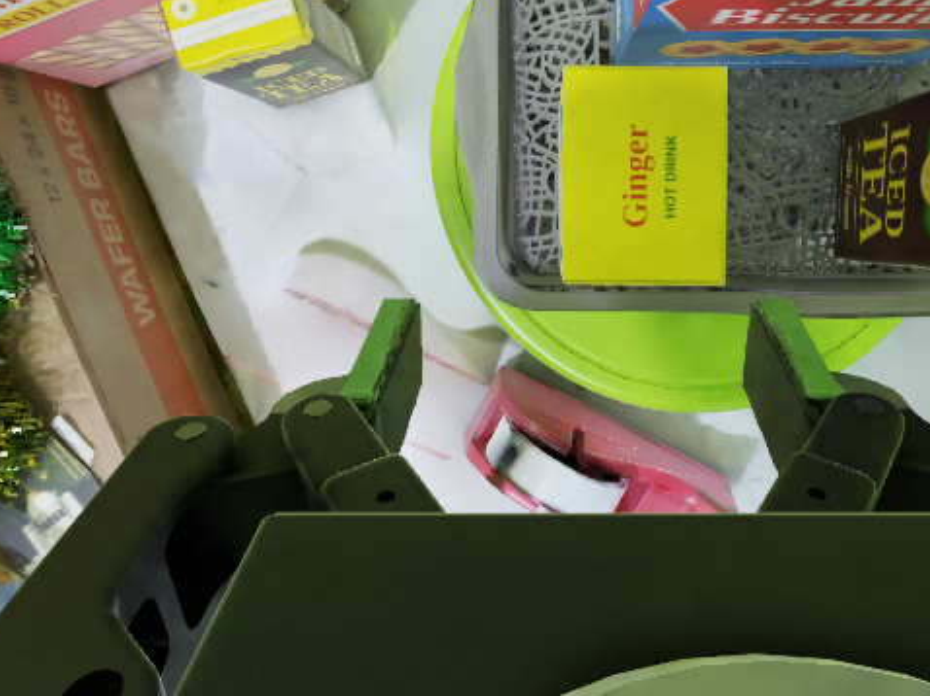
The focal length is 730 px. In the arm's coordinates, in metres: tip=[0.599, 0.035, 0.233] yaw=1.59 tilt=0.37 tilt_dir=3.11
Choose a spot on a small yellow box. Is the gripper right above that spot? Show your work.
Small yellow box: at (639, 216)
Where the gripper would land: (565, 274)
Offset right in the image ≈ 0.019 m
Offset up in the image ≈ 0.025 m
Image right, in the arm's axes = (cos(yaw), sin(yaw)) = (cos(1.59), sin(1.59)) = (-0.019, 1.000)
Image up, in the arm's axes = (-sin(yaw), cos(yaw)) = (-1.000, -0.019)
Move = offset right · image right + offset up · image up = 0.019 · (-0.019, 1.000) + 0.025 · (-1.000, -0.019) = (-0.025, 0.019) m
Goal = tip + move = (0.599, 0.035) + (-0.025, 0.019) = (0.574, 0.054) m
Distance to move = √((-0.025)² + 0.019²) = 0.031 m
Lined up (within 0.02 m)? 0.031 ≥ 0.02, so no
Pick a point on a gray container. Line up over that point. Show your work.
Gray container: at (493, 61)
Where the gripper would land: (565, 274)
Offset right in the image ≈ -0.031 m
Offset up in the image ≈ 0.093 m
Image right, in the arm's axes = (cos(yaw), sin(yaw)) = (cos(1.59), sin(1.59)) = (-0.019, 1.000)
Image up, in the arm's axes = (-sin(yaw), cos(yaw)) = (-1.000, -0.019)
Move = offset right · image right + offset up · image up = -0.031 · (-0.019, 1.000) + 0.093 · (-1.000, -0.019) = (-0.092, -0.033) m
Goal = tip + move = (0.599, 0.035) + (-0.092, -0.033) = (0.507, 0.002) m
Distance to move = √((-0.092)² + (-0.033)²) = 0.098 m
Lined up already (within 0.02 m)? 0.098 ≥ 0.02, so no
